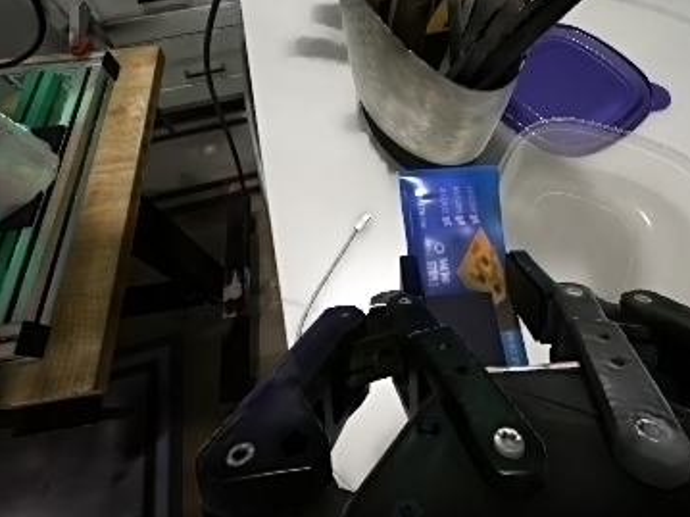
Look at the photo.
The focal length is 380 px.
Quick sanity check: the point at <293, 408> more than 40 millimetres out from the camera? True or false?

true

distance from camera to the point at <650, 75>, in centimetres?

Around 34.0 centimetres.

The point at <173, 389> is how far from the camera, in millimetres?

1244 millimetres from the camera.

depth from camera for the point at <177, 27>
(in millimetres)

1179 millimetres or so.

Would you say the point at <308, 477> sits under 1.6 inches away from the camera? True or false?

false

